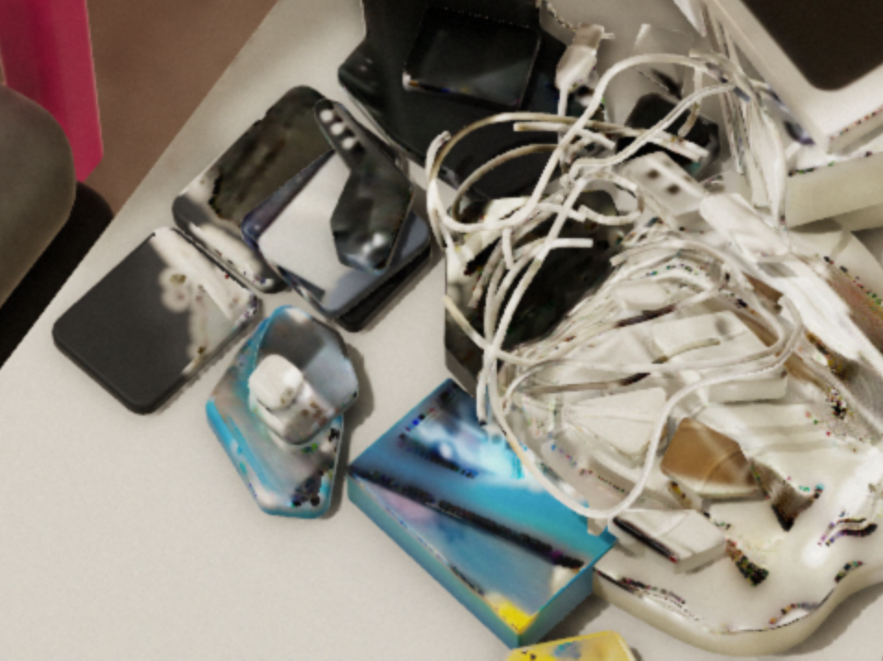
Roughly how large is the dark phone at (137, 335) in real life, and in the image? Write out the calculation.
Real size ≈ 7.7 cm
Opposite edges: (92, 378), (217, 261)
Size in the image = √((217 − 92)² + (378 − 261)²) = 171 px
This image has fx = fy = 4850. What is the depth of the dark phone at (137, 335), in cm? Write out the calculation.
Distance from the camera = focal length × real size / size in the image = 4850 × 7.7 / 171 = 218.4 cm
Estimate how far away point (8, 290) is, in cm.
232.5
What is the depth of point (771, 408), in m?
2.075
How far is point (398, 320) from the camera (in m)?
2.136
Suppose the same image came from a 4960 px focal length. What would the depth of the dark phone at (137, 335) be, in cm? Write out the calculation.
Distance from the camera = focal length × real size / size in the image = 4960 × 7.7 / 171 = 223.3 cm
